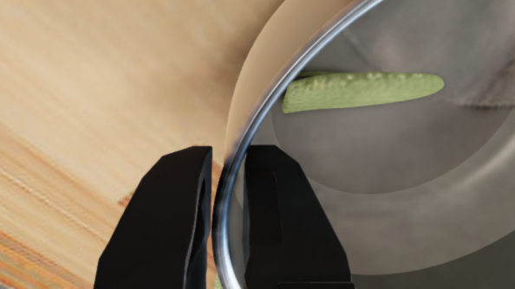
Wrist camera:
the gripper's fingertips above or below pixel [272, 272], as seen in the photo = Above
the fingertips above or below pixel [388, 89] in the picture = Below
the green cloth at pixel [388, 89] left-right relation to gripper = Right
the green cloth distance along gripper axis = 4.2 cm
